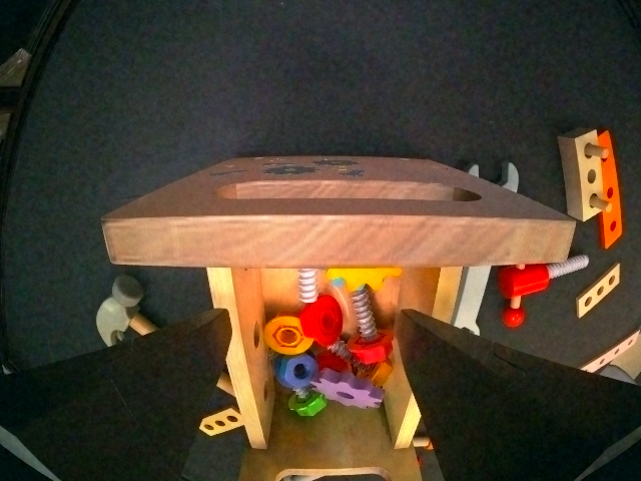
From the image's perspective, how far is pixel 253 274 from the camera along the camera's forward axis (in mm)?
172

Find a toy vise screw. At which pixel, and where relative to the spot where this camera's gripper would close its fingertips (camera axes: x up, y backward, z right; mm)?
(512, 280), offset (-4, -96, 143)

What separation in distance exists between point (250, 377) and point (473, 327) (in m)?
0.175

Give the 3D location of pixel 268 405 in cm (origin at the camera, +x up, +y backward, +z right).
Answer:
(-12.5, -20.1, -3.9)

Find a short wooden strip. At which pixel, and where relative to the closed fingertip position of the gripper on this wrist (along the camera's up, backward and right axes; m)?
(604,286), offset (-0.023, -0.120, 0.302)

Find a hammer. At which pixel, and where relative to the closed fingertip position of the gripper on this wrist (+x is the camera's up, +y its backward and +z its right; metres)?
(108,313), offset (-0.033, -0.102, -0.168)

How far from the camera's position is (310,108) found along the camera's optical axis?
167 mm

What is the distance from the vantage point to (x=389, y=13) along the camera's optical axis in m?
0.144

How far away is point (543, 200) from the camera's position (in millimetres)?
186

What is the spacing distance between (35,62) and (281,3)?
0.202 meters

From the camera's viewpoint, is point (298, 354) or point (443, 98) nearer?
point (443, 98)

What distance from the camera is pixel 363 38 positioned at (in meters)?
0.151

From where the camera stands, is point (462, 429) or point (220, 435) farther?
point (220, 435)

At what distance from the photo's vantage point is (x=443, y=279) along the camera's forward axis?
129 millimetres

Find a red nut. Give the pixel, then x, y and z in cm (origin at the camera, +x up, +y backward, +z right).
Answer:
(328,312), at (-4.7, -19.1, 0.5)

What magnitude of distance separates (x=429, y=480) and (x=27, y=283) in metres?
0.617

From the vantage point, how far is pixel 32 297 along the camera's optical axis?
22.2 centimetres

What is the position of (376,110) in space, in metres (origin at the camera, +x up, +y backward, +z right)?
(0.079, -0.167, 0.034)

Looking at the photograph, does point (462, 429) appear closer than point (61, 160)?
Yes

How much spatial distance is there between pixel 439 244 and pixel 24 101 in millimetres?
315

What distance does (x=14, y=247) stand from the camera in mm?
200
